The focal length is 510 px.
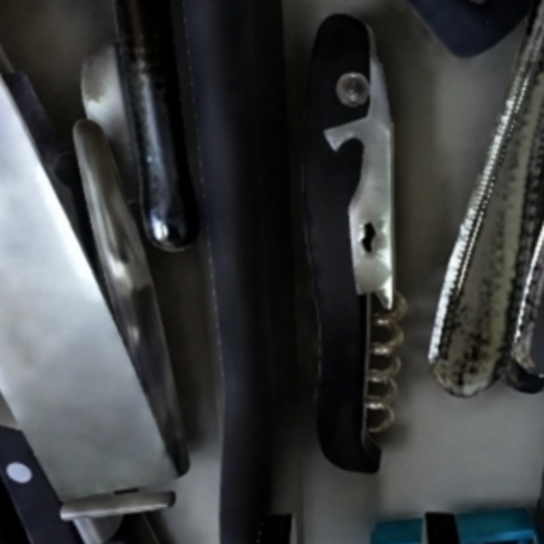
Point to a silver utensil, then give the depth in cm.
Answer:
[469, 370], 13.7 cm

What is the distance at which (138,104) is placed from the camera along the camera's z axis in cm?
12.5

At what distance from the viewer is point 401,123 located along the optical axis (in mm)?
129

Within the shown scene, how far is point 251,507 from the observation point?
0.144 metres

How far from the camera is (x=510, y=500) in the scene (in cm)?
16.7

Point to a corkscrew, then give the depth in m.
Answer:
[355, 237], 0.127 m

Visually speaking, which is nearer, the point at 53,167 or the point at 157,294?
the point at 53,167

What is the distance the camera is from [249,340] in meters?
0.141

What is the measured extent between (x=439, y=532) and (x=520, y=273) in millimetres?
67

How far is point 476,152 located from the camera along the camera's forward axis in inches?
5.03

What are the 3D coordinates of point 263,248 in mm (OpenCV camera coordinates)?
(-1, -6, 136)

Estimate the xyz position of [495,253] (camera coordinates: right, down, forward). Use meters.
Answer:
(0.058, -0.005, 0.122)

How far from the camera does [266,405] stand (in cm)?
14.9

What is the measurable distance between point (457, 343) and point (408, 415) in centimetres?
3.9

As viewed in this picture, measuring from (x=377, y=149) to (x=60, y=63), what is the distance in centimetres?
8.1

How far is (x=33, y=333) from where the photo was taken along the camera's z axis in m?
0.147

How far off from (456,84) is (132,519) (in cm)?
17.1
